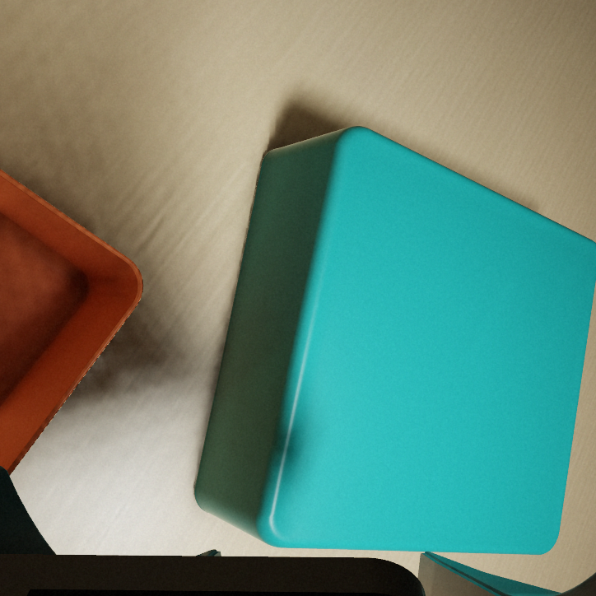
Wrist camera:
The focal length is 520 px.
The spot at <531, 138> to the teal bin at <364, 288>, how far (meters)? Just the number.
0.239
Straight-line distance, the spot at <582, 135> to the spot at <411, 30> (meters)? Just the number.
0.178
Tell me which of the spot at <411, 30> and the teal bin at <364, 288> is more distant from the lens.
spot at <411, 30>
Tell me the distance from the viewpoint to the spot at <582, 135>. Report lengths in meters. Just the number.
0.410
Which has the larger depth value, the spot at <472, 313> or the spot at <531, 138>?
spot at <531, 138>
